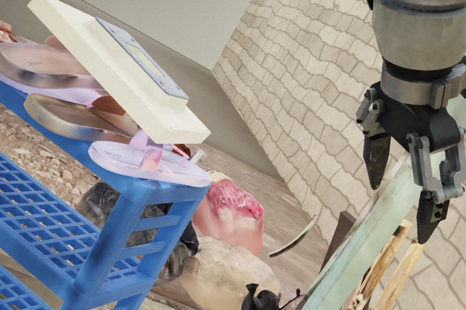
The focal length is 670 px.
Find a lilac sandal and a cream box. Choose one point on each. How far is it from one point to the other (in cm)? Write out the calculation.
Lilac sandal: at (169, 166), depth: about 76.8 cm
Cream box: at (124, 83), depth: about 68.6 cm
Difference across the image: about 8.8 cm
Depth difference = 76.8 - 68.6 = 8.2 cm
Straight-line distance = sqrt(difference across the image^2 + depth difference^2) = sqrt(8.8^2 + 8.2^2) = 12.0 cm
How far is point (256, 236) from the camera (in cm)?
139.4
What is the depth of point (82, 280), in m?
0.73
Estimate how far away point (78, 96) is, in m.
0.83
